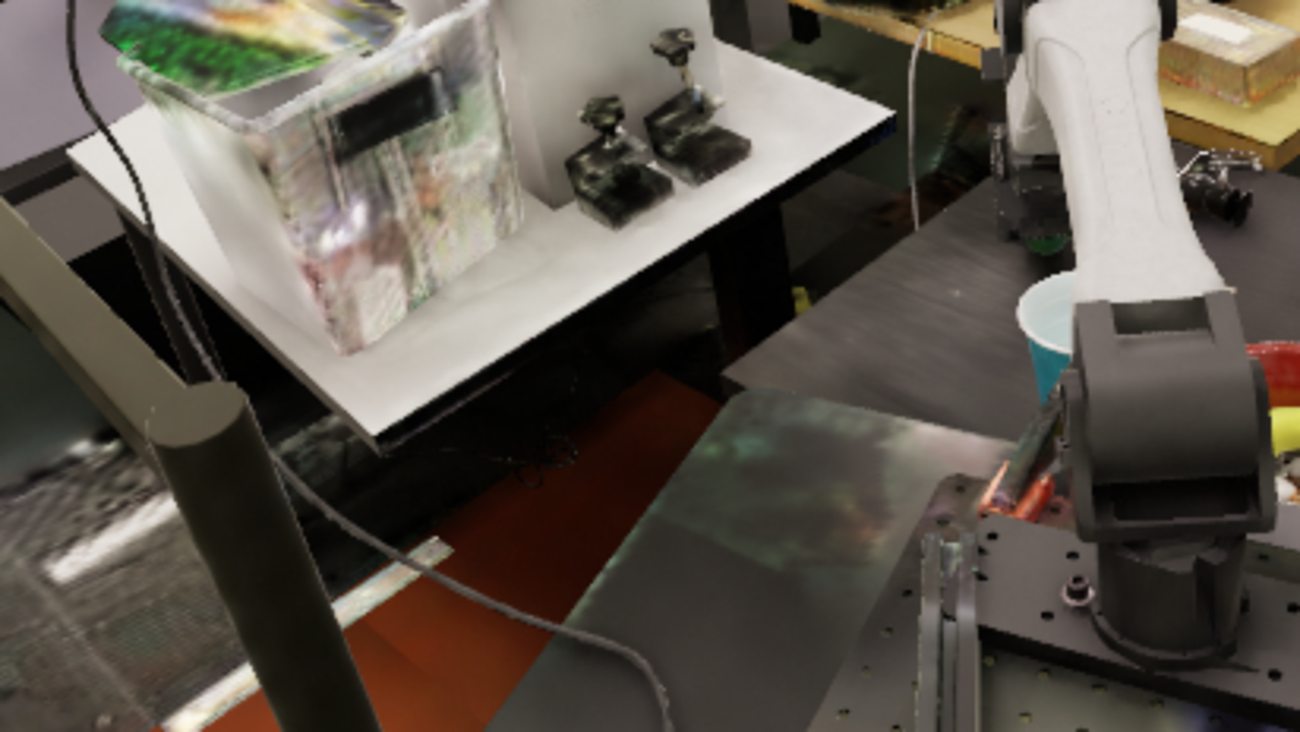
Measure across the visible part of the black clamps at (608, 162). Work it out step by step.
Actual size ≈ 8.7 cm
Edge pixels: (573, 185), (641, 142)
Size in the image = √((641 − 573)² + (185 − 142)²) = 80 px
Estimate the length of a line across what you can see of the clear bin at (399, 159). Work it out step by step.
Actual size ≈ 34.8 cm
Edge pixels: (187, 182), (491, 12)
Size in the image = √((491 − 187)² + (182 − 12)²) = 348 px
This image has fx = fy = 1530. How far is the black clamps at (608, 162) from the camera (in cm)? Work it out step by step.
Distance from the camera = focal length × actual size ÷ size in the image = 1530 × 8.7 ÷ 80 = 166.4 cm
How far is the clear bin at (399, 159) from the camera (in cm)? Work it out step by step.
Distance from the camera = focal length × actual size ÷ size in the image = 1530 × 34.8 ÷ 348 = 153.0 cm
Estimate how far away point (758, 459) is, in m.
0.863
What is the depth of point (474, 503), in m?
2.240
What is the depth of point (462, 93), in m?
1.503
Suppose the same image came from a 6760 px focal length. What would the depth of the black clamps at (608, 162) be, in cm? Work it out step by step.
Distance from the camera = focal length × actual size ÷ size in the image = 6760 × 8.7 ÷ 80 = 735.1 cm
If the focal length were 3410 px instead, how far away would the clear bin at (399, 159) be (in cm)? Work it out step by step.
Distance from the camera = focal length × actual size ÷ size in the image = 3410 × 34.8 ÷ 348 = 341.0 cm
